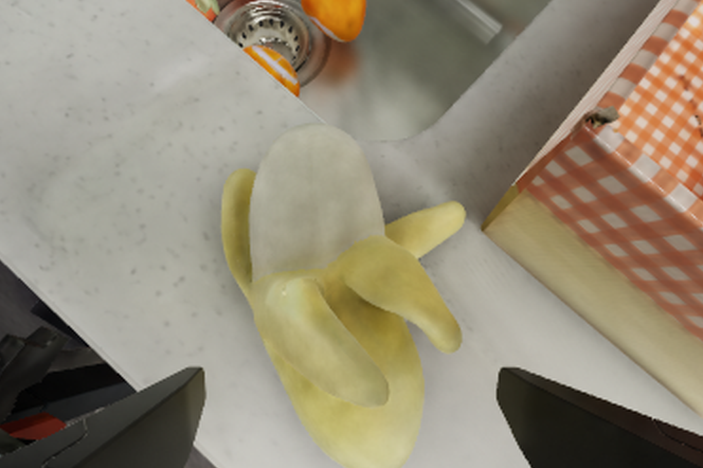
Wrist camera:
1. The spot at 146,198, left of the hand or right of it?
left
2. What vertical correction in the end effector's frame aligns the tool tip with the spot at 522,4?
up: 209 mm
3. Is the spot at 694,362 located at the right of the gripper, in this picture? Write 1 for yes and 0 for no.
1
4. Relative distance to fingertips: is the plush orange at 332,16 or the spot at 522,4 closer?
plush orange at 332,16
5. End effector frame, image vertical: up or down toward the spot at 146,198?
up
